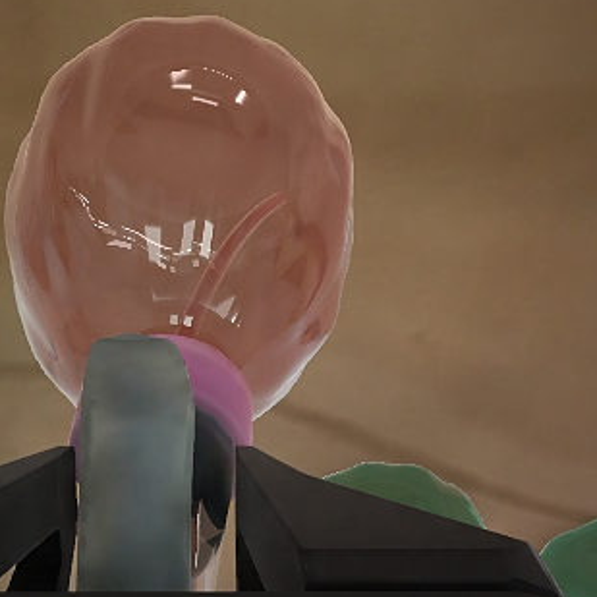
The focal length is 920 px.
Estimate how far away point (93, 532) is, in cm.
11.6
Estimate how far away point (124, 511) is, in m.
0.12
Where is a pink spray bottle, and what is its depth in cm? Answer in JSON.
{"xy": [140, 188], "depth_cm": 17.8}
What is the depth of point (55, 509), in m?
0.12
